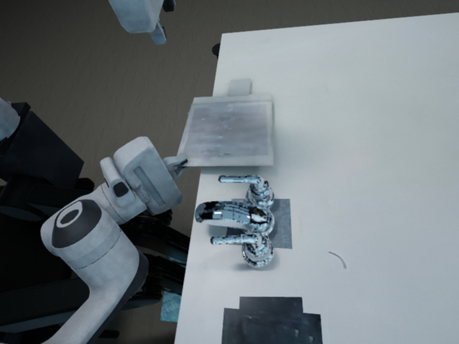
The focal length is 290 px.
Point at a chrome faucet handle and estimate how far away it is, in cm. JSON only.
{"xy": [257, 243], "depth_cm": 44.1}
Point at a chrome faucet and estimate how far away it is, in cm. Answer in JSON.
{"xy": [257, 223], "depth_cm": 49.5}
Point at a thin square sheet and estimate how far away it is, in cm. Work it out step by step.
Location: (235, 125)
Endpoints: (186, 122), (272, 122)
Span in the image = 272 - 186 = 86 px
Physical span ≈ 19.7 cm
Distance from the camera = focal length · physical span / span in the image = 290 · 19.7 / 86 = 66.4 cm
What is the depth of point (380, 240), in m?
0.491
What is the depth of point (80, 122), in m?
1.761
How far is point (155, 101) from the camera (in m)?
1.761
